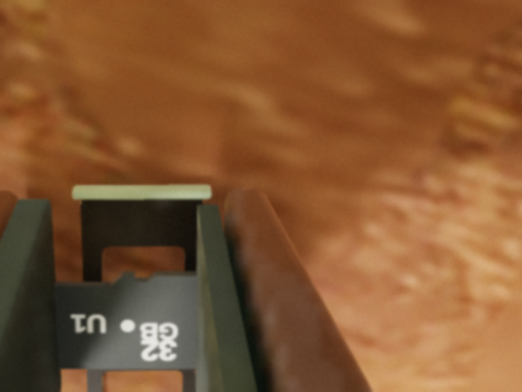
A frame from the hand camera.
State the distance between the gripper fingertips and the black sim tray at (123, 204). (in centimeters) 1.1
